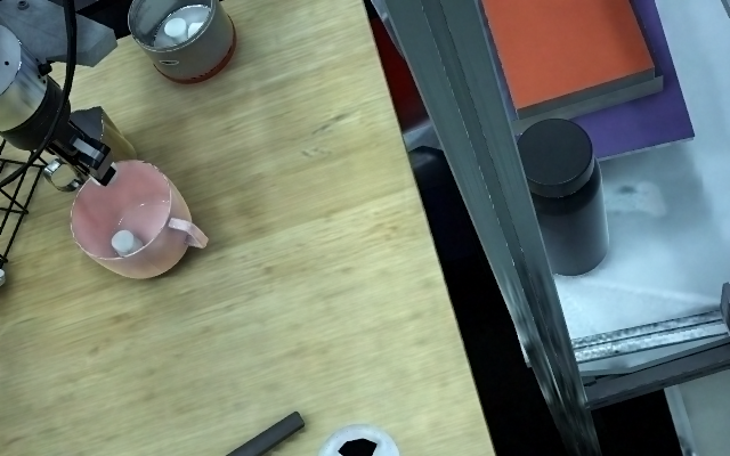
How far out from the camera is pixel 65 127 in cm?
106.7

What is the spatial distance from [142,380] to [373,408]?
0.909 ft

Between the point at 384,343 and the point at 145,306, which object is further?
the point at 145,306

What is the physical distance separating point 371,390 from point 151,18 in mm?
574

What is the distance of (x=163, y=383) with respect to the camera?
1.226m

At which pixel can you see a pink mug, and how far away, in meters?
[169,224], 1.211 meters

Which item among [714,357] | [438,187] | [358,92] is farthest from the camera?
[438,187]

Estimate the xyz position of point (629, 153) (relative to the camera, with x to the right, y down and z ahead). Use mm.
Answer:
(285, -81, 1169)

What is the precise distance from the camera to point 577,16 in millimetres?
1178

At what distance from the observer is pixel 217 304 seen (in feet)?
4.100

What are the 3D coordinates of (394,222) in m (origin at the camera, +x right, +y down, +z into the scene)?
(0.033, -0.006, 1.236)

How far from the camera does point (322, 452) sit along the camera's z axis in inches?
45.07

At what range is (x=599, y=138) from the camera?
1175mm

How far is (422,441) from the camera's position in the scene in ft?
3.688

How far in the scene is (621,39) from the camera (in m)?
1.153

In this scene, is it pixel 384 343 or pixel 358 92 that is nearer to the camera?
pixel 384 343

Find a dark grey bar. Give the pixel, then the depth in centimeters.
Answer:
(285, 428), 115.2 centimeters

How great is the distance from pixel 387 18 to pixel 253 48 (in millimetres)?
299

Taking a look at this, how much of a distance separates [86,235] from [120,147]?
0.124 m
